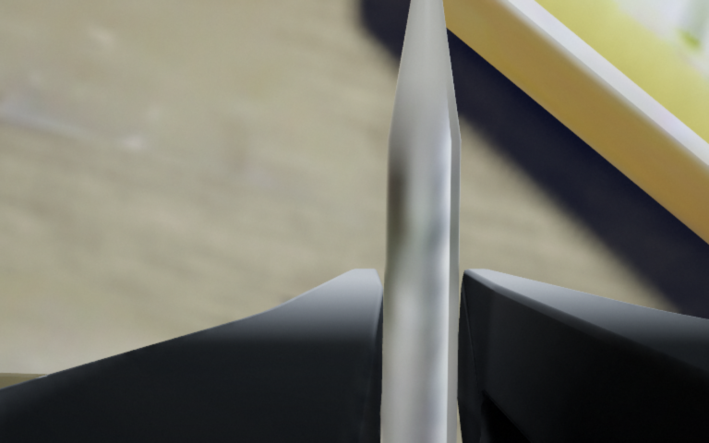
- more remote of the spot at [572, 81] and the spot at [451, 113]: the spot at [572, 81]
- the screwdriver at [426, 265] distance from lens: 7.3 centimetres
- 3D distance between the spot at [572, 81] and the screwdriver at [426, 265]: 6.2 centimetres
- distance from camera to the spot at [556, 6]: 14.0 centimetres
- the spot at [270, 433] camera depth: 2.0 centimetres
